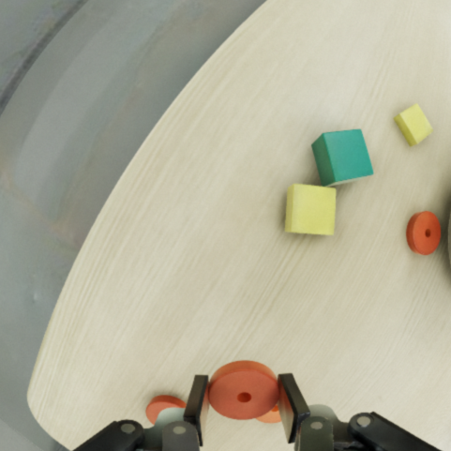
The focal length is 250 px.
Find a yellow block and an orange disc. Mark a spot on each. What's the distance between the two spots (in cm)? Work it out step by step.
Yellow block: pixel (305, 200), depth: about 15.6 cm
Orange disc: pixel (421, 230), depth: about 16.3 cm
Difference across the image: about 10.9 cm
Depth difference = 16.3 - 15.6 = 0.7 cm
Total distance = sqrt(difference across the image^2 + depth difference^2) = sqrt(10.9^2 + 0.7^2) = 10.9 cm
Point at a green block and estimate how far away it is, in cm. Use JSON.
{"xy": [350, 154], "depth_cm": 15.0}
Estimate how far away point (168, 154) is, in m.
0.173
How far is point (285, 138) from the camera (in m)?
0.176
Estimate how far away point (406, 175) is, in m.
0.176
